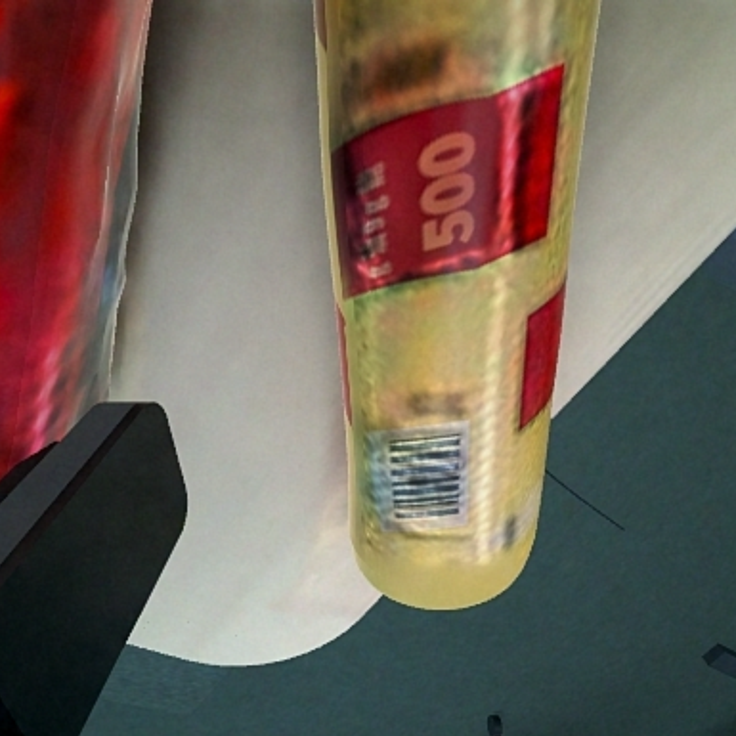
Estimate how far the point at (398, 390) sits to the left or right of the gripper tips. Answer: 1.3 cm to the left.
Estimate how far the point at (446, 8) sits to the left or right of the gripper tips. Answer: 0.4 cm to the left.
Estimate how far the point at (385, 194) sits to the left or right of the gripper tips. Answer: 1.5 cm to the left.
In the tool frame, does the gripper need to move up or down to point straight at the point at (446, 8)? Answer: Up.
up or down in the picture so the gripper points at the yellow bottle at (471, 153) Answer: Up.
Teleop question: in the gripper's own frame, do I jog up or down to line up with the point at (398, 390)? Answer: Down.
